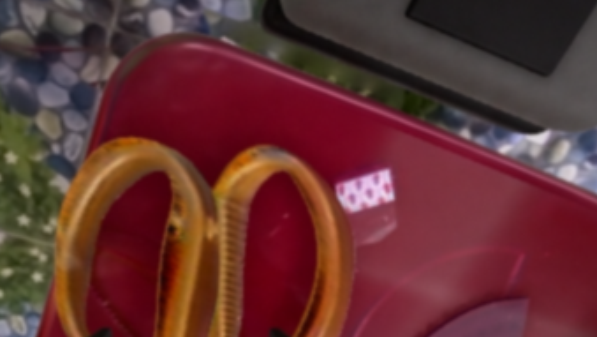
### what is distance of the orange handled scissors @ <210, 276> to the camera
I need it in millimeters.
111 mm

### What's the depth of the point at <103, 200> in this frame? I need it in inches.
3.7 in

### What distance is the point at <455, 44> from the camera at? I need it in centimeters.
49.5 cm

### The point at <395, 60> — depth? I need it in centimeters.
51.1 cm

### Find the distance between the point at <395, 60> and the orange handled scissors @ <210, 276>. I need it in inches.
17.9 in

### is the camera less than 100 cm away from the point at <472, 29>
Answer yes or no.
yes

